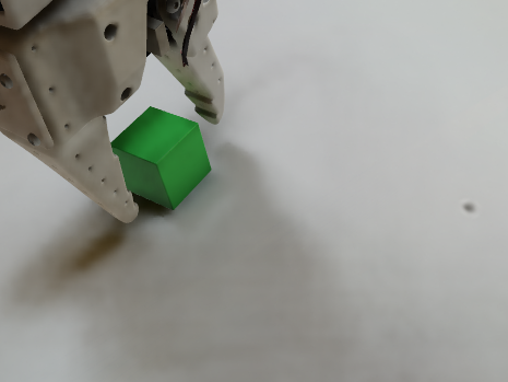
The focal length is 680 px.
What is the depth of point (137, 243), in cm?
25.5
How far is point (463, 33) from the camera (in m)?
0.307
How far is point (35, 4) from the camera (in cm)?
15.8
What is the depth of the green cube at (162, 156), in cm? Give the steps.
Actual size ≈ 3.5 cm
Edges: (129, 124), (195, 187)
Apparent size = sqrt((195 - 129)^2 + (187 - 124)^2) = 91 px
Distance from the camera = focal length * actual size / apparent size = 680 * 3.5 / 91 = 26.2 cm
